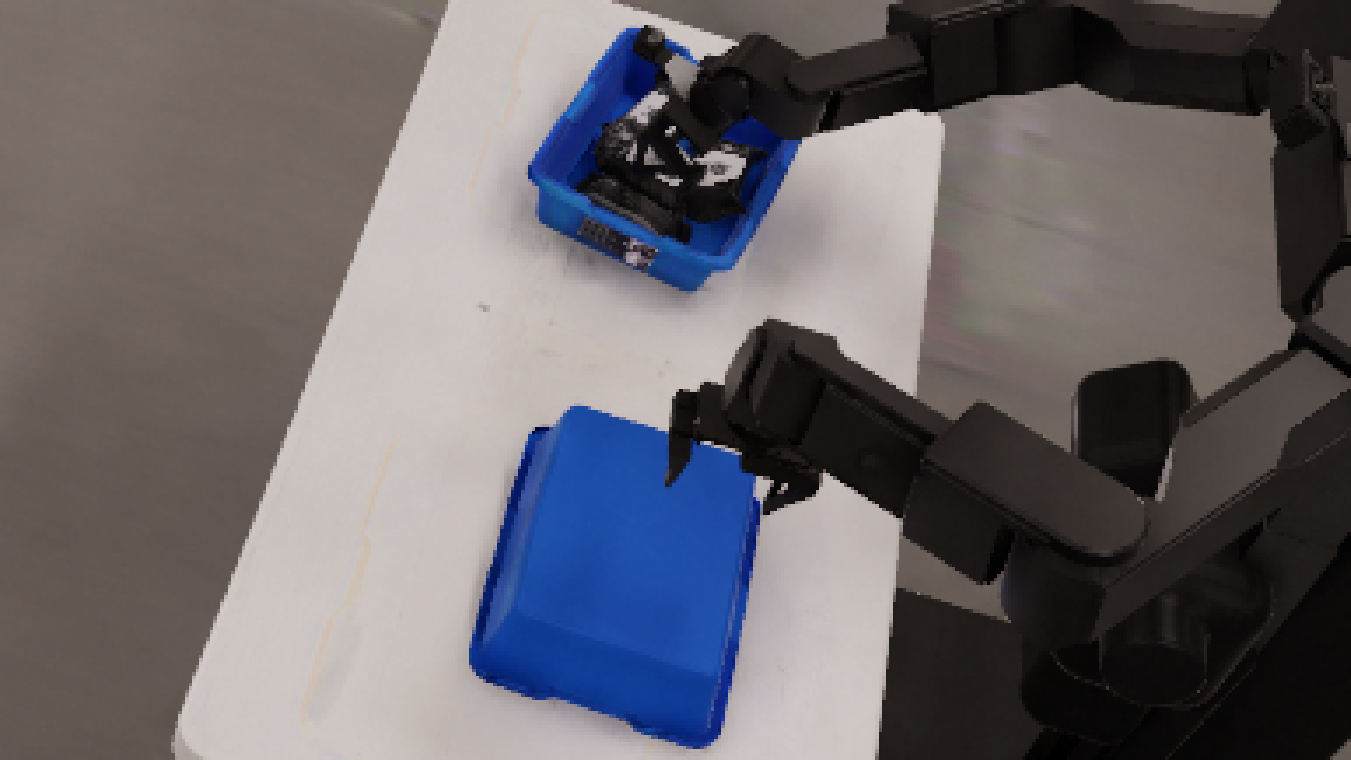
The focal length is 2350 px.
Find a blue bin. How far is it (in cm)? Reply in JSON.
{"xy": [586, 520], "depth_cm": 213.9}
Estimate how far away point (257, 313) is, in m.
3.386
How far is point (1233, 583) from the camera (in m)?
2.280
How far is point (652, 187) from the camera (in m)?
2.544
